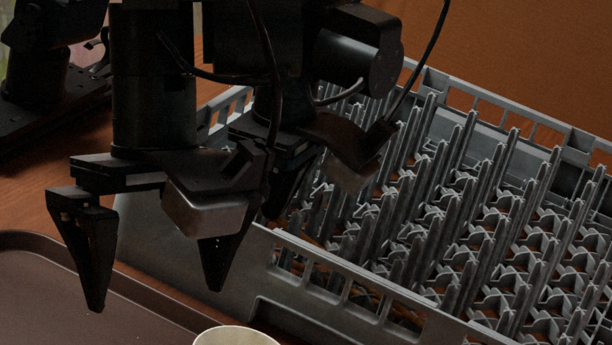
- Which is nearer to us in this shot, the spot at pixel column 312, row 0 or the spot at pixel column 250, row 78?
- The spot at pixel column 250, row 78
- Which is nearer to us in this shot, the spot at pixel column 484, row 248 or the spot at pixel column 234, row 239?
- The spot at pixel column 234, row 239
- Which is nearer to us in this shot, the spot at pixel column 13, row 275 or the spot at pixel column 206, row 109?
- The spot at pixel column 13, row 275
